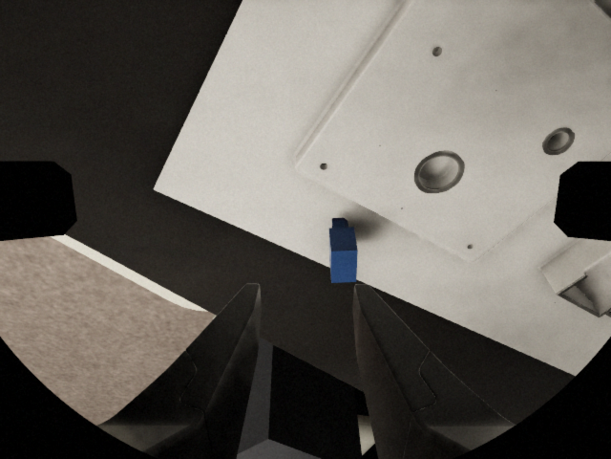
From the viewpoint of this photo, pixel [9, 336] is 1.550 m away.
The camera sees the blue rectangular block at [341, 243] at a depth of 0.189 m.
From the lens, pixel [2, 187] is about 0.016 m away.
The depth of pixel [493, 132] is 0.168 m.
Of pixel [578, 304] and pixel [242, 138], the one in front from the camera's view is pixel [242, 138].
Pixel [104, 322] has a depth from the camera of 1.508 m.
